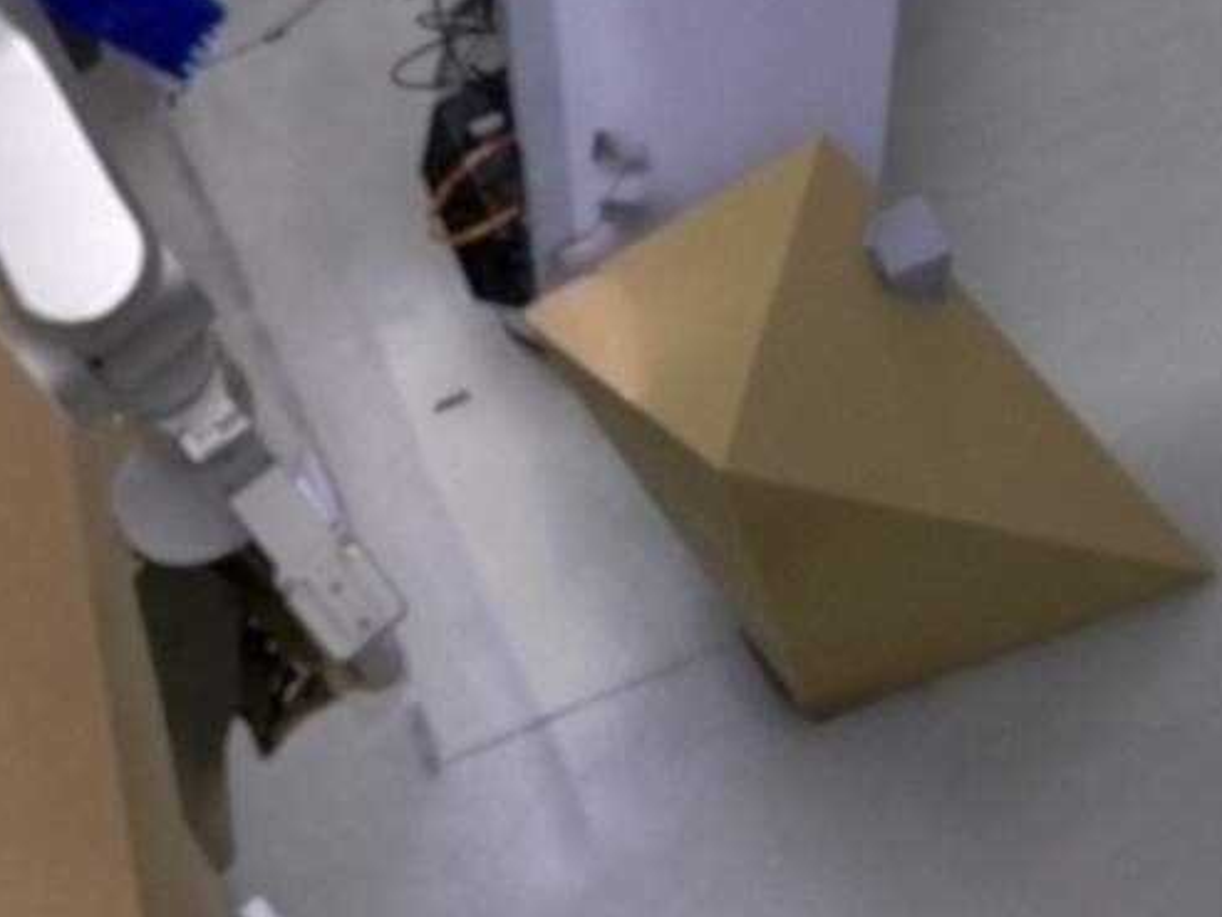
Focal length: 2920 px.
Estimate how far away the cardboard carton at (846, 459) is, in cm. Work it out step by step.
True span: about 22.9 cm
Endpoints: (699, 565), (1009, 342)
Apparent span = sqrt((1009 - 699)^2 + (565 - 342)^2) = 382 px
Distance from the camera = focal length * true span / apparent span = 2920 * 22.9 / 382 = 175.0 cm
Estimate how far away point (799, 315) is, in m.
1.608
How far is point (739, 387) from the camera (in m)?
1.570
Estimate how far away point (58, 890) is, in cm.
155.9
